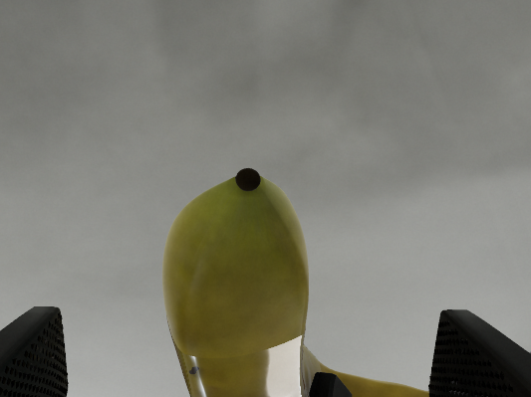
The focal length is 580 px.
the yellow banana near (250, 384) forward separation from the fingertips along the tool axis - 1 centimetre.
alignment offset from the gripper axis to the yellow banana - Right 0 centimetres, down 2 centimetres.
